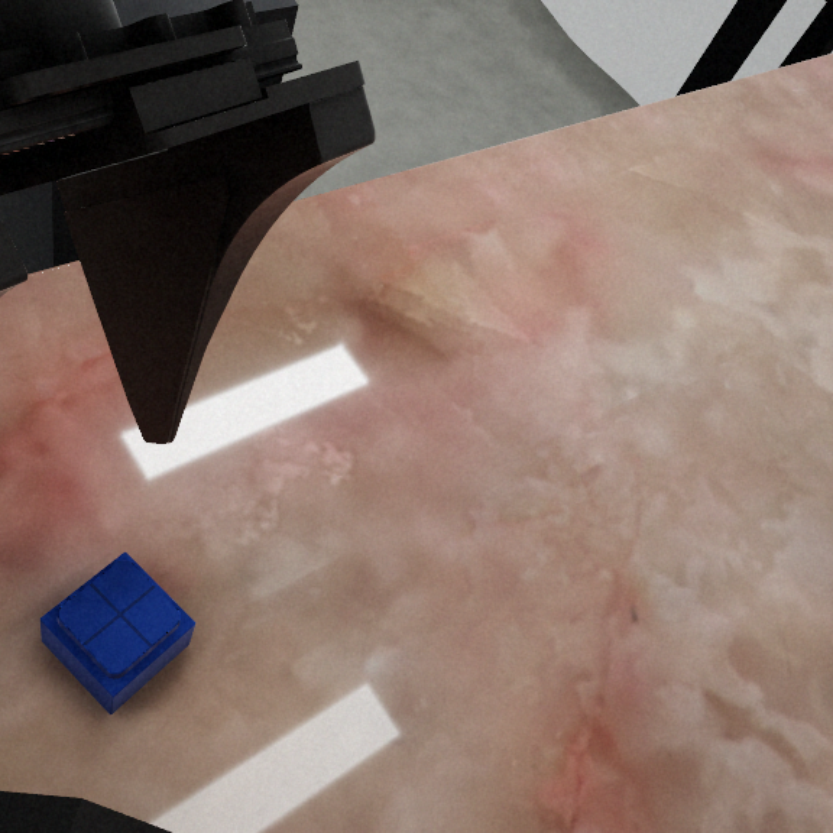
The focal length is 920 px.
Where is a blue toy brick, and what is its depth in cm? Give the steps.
Location: (113, 661)
Endpoints: (70, 672), (161, 588)
Size in the image = √((161 − 70)² + (672 − 588)²) = 124 px
Physical size ≈ 3.7 cm
Distance from the camera = focal length × physical size / size in the image = 920 × 3.7 / 124 = 27.5 cm
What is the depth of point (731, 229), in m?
0.49
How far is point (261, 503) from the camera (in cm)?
32.7
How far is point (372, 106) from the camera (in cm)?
165.1
